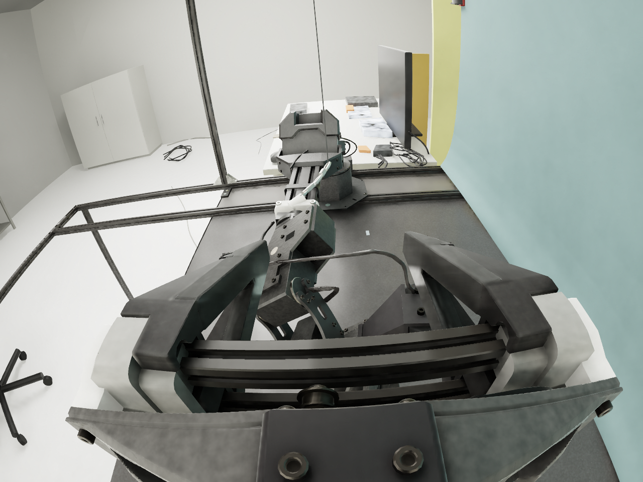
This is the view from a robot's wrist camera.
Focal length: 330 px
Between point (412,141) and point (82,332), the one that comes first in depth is point (412,141).
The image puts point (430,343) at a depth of 8 centimeters.
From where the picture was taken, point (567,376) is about 7 centimeters away.
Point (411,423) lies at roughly 4 centimeters from the camera.
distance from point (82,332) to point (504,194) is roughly 205 centimeters
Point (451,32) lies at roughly 121 centimeters from the camera.
